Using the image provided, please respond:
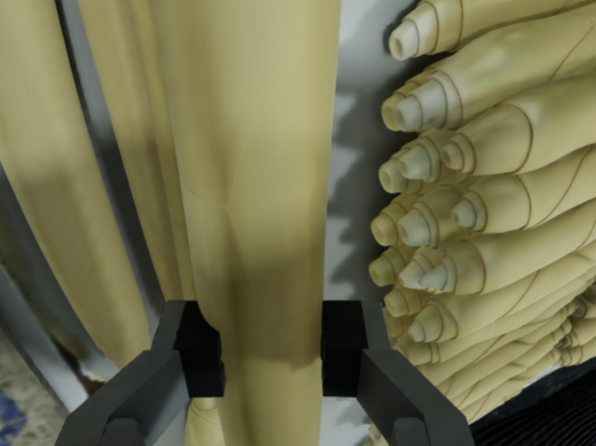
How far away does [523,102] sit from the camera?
0.198 meters

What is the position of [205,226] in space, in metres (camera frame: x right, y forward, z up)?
(-0.018, 0.089, -0.001)

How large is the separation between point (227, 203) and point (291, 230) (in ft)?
0.047

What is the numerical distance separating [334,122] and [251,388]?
0.162 meters

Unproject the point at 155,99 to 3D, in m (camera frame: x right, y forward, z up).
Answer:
(-0.051, 0.164, 0.044)

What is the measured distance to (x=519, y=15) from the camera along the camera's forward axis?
224mm

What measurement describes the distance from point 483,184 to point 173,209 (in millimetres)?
143

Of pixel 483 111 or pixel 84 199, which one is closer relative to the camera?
pixel 84 199

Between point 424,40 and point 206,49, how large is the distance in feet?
0.560

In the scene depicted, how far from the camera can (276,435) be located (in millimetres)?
127

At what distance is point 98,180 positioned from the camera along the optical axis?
0.188 metres

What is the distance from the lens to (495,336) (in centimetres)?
33.4

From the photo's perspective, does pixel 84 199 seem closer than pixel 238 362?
No

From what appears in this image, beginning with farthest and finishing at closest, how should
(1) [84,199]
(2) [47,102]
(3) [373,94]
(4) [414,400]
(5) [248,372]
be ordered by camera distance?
(3) [373,94] > (1) [84,199] > (2) [47,102] > (5) [248,372] > (4) [414,400]

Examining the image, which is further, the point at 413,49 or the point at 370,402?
the point at 413,49

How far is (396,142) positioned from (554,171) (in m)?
0.084

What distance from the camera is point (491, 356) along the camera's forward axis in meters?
0.354

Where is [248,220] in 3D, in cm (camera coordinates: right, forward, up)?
(-0.9, 8.6, 0.0)

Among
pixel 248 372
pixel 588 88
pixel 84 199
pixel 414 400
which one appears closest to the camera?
pixel 414 400

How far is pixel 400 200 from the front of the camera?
0.280 meters

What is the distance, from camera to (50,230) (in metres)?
0.184

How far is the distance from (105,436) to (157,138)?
0.119 meters

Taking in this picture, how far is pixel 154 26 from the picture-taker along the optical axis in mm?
148
